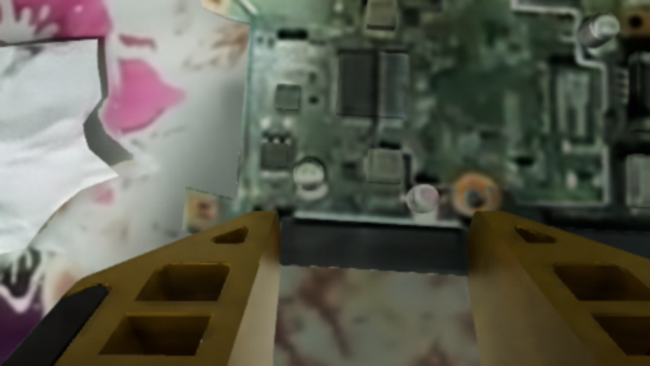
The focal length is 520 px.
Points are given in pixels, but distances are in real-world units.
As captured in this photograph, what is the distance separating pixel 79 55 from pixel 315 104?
7.4 centimetres

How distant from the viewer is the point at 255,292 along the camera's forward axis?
0.075 m

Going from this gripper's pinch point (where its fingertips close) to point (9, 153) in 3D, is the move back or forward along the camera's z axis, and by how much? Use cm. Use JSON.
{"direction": "forward", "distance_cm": 3.2}

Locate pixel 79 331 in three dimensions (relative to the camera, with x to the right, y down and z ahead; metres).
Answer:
(-0.030, 0.018, 0.064)

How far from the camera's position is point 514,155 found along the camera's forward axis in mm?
109

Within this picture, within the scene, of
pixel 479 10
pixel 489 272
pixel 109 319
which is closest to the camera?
pixel 109 319

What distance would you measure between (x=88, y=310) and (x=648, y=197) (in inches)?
4.09

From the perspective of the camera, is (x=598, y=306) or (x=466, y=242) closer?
(x=598, y=306)

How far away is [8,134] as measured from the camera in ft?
0.451

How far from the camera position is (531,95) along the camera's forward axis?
0.111 m

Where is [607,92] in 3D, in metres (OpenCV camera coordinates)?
(0.060, -0.019, 0.111)

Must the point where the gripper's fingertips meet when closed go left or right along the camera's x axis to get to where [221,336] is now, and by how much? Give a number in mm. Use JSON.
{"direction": "left", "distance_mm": 22}

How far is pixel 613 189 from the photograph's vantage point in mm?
109

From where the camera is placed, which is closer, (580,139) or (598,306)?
(598,306)

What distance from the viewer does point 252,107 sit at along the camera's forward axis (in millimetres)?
111

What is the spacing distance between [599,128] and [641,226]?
22mm

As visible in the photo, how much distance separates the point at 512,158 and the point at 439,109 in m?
0.018

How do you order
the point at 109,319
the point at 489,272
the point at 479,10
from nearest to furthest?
the point at 109,319 → the point at 489,272 → the point at 479,10

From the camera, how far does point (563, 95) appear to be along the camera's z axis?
0.111m

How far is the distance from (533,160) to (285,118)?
0.053 m

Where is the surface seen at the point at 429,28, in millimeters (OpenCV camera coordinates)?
(23, -33, 113)

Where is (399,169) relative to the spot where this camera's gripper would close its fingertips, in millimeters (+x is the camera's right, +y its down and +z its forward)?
(5, -12, 3)

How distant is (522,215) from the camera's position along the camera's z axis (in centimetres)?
10.8

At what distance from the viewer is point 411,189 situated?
106 mm

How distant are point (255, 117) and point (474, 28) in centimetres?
5.1

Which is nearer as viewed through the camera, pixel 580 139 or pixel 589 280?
pixel 589 280

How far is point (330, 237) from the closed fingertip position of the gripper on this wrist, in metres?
0.009
